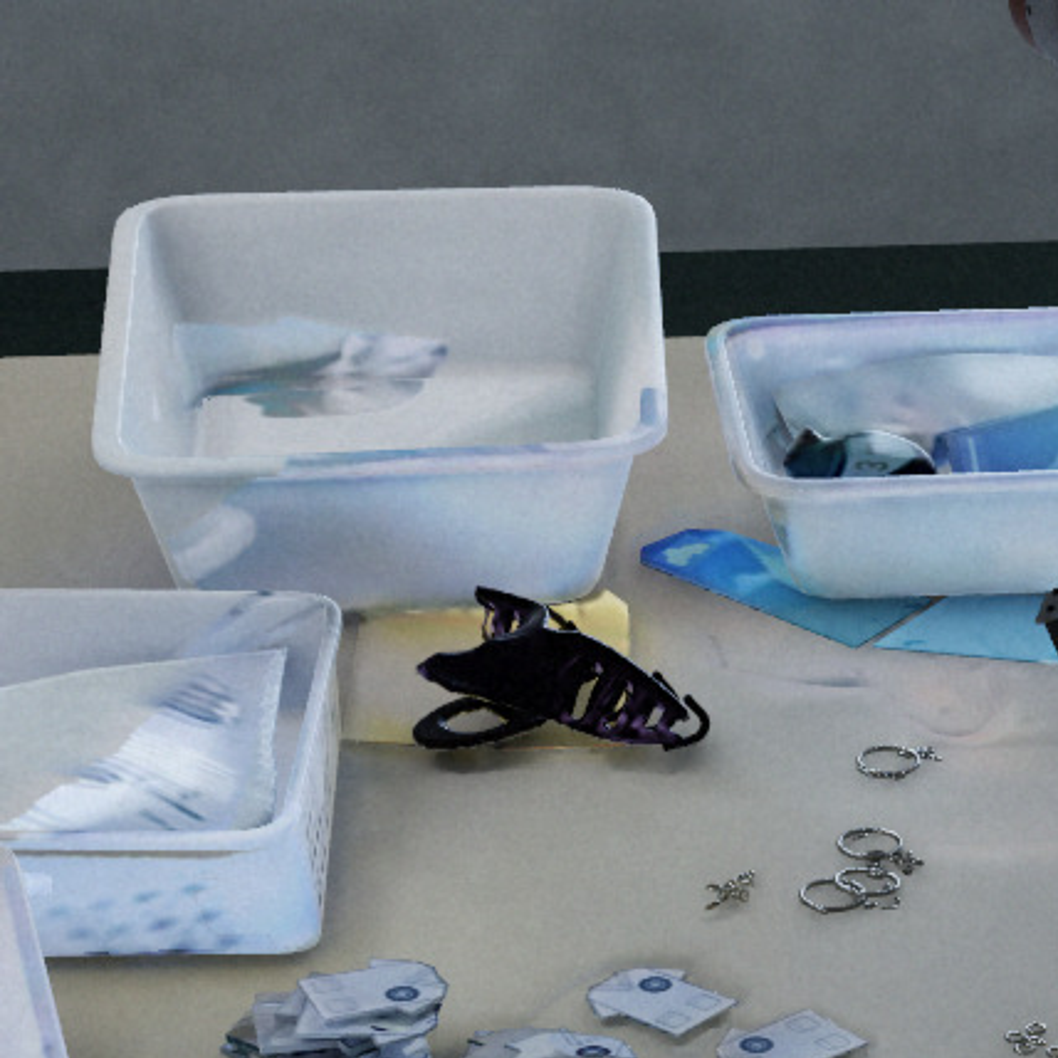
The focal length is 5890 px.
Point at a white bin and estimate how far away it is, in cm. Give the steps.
Location: (488, 433)
Endpoints: (94, 407), (666, 394)
Size in the image = sqrt((666 - 94)^2 + (407 - 394)^2) = 572 px
Physical size: about 24.2 cm
Distance = focal length * physical size / size in the image = 5890 * 24.2 / 572 = 249.2 cm
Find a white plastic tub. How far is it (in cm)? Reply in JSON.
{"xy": [883, 542], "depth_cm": 248.0}
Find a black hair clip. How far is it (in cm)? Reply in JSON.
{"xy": [552, 676], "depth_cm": 236.1}
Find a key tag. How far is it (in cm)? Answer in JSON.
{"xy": [821, 1039], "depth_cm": 213.9}
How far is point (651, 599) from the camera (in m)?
2.507
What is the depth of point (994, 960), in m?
2.203
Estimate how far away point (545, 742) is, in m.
2.373
